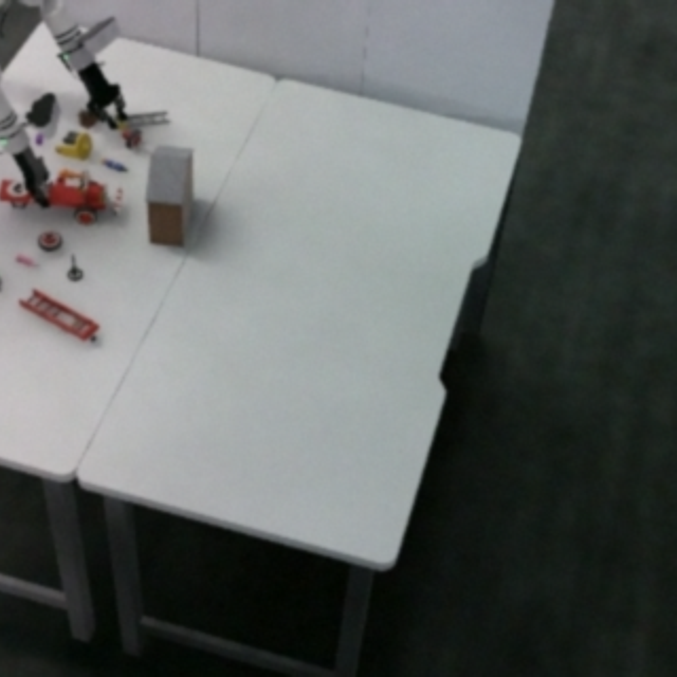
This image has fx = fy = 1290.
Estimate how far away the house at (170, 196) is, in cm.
265.9
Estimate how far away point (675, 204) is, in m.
4.03
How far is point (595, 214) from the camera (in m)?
3.96
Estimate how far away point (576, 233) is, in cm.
390.0
